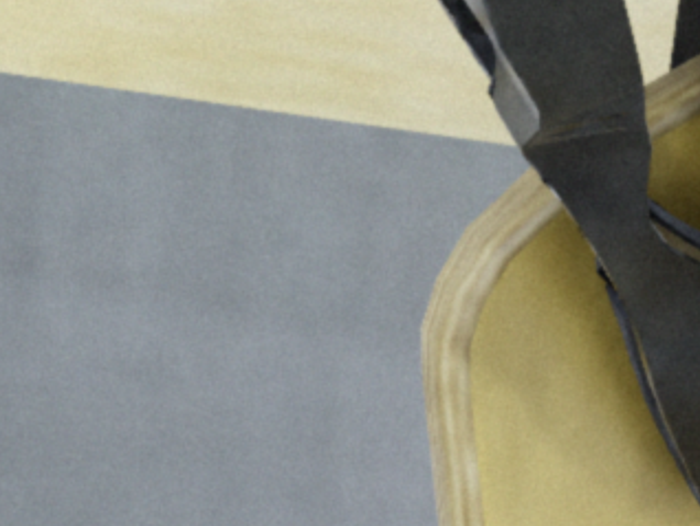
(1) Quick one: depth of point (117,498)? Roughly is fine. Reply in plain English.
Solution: Relative to the camera, point (117,498) sits at a depth of 146 cm.
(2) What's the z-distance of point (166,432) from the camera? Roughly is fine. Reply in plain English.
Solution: From the viewpoint of this photo, point (166,432) is 145 cm away.
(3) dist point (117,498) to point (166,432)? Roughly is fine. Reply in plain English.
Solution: The direct distance between point (117,498) and point (166,432) works out to 3 cm.
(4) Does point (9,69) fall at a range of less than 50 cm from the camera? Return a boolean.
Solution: false
